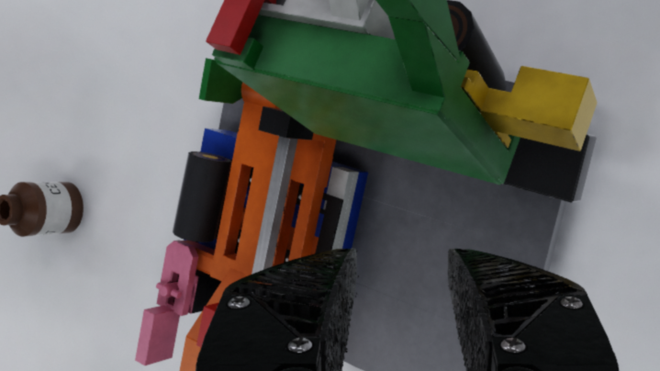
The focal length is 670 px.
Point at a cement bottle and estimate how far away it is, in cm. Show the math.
Position in the image: (54, 208)
Endpoints: (39, 182), (39, 235)
Size in the image = 235 - 182 = 53 px
Physical size ~ 3.9 cm
Distance = focal length * physical size / size in the image = 670 * 3.9 / 53 = 49.3 cm
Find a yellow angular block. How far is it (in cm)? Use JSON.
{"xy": [565, 104], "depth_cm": 22.0}
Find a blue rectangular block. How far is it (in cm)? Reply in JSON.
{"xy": [341, 185], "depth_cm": 35.9}
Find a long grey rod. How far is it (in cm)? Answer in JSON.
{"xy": [266, 230], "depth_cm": 34.1}
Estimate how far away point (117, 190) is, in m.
0.495
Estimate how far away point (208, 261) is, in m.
0.392
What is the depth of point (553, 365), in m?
0.128
